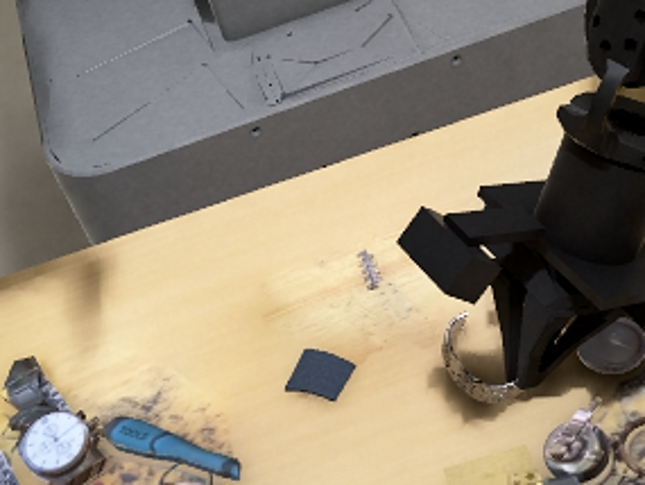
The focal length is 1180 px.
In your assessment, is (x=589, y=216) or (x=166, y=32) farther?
(x=166, y=32)

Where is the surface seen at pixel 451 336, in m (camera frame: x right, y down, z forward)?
(0.077, 0.056, 0.696)

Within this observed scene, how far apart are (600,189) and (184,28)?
1.844 ft

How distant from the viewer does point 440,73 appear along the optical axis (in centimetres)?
95.0

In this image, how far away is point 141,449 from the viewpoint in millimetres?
688

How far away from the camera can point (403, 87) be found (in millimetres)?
949

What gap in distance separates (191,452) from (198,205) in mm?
332

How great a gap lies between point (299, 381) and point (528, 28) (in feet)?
1.300

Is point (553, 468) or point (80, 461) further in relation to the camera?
point (80, 461)

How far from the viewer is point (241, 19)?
993 millimetres

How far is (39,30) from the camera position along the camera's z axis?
42.29 inches

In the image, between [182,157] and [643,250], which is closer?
[643,250]

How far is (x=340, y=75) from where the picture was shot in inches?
37.12

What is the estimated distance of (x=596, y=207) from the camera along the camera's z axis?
1.838 ft

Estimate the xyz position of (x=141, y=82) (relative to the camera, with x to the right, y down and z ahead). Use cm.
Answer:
(-15.0, -13.2, 99.0)

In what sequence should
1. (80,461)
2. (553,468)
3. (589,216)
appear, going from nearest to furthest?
(589,216), (553,468), (80,461)

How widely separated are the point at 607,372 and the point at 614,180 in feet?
0.487

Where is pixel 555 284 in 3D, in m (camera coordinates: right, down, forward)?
(0.116, 0.021, 0.582)

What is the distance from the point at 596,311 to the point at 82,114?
1.724ft

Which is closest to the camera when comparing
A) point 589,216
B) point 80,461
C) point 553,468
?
point 589,216

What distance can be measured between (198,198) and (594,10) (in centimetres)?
48.9

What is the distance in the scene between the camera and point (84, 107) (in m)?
0.983

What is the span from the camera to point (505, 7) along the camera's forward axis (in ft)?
3.140
